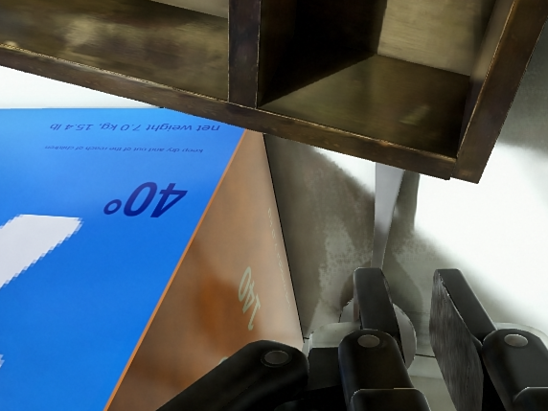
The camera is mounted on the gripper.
<question>Can you tell how far the point at 408,334 is from the camera? Round it. Reply in plain English.</question>
<answer>I'd estimate 13 in.</answer>
<question>Give the depth of the point at 115,371 relative to the camera. Round it. Reply in plain English.</question>
<answer>Somewhere near 7 in.</answer>
<question>As seen in the photo, which lies farther from the camera: the point at 281,375 or the long handled spoon at 389,188? Reply in plain English.</question>
<answer>the long handled spoon at 389,188</answer>
<question>i need the depth for the point at 68,284
Round it. Reply in plain English.</question>
<answer>Looks like 8 in.</answer>
